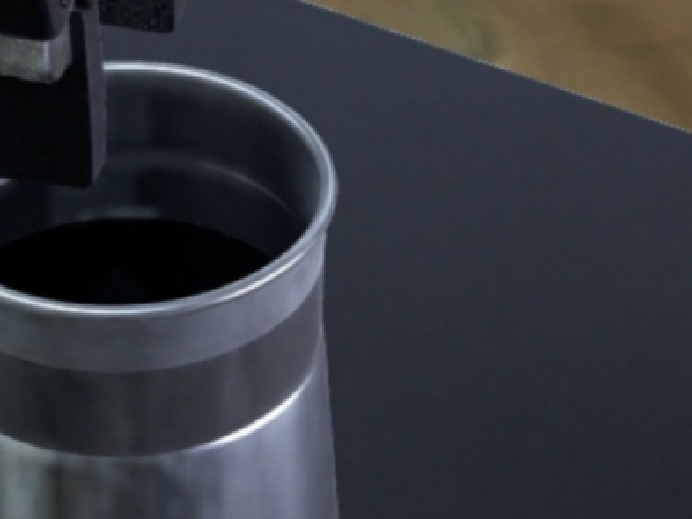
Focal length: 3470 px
Tell me how far it is between pixel (x=659, y=185) and pixel (x=409, y=208). Answer in millimeters. Leave out the unit. -> 77
I wonder if pixel (x=2, y=486) is further away from the camera than pixel (x=536, y=157). -> no
Where along the depth axis is pixel (x=236, y=356), counting from the camera in millimeters? Leave out the unit. -> 648
What distance separates pixel (x=603, y=403) from the camera in millimeters? Leave out the unit. -> 973
How far from the camera would you say pixel (x=321, y=488) is in millimeters? Leave out the unit. -> 692
Please determine how far apart pixel (x=536, y=157) and pixel (x=2, y=486) are. Answer in millimeters. Leave out the unit. -> 429
How far would I have to move to get from pixel (x=603, y=403) to pixel (x=321, y=488) in a straight line in millimeters? Leave out the unit. -> 292
Depth to pixel (x=659, y=185), please. Answer in millimeters. Leave out the unit. -> 1057
